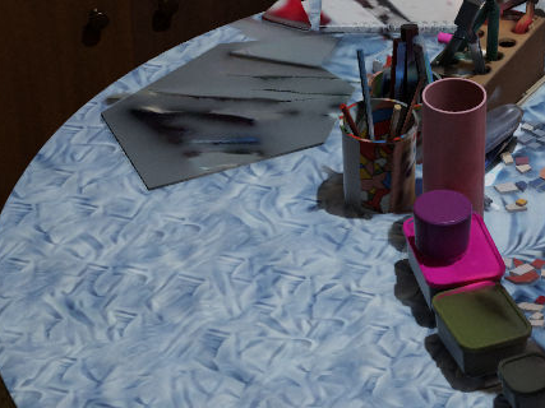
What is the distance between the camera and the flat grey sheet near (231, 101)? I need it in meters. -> about 3.18 m
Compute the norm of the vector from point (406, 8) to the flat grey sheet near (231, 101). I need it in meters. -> about 0.31 m
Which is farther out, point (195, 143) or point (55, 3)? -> point (55, 3)
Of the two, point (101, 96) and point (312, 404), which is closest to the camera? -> point (312, 404)
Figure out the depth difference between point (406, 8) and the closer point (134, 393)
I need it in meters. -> about 0.61 m
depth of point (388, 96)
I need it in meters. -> about 3.10 m
